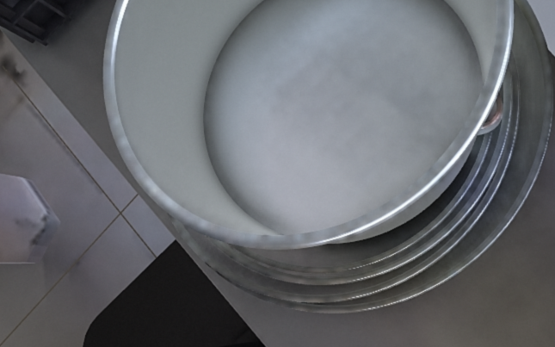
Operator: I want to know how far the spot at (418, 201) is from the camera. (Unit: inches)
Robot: 8.9 inches
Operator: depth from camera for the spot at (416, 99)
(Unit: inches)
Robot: 10.7 inches
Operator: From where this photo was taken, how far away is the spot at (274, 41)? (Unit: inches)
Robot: 11.9 inches
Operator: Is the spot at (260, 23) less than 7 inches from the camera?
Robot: no
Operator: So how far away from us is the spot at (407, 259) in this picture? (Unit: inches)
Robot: 10.7 inches
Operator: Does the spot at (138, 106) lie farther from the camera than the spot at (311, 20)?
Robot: no
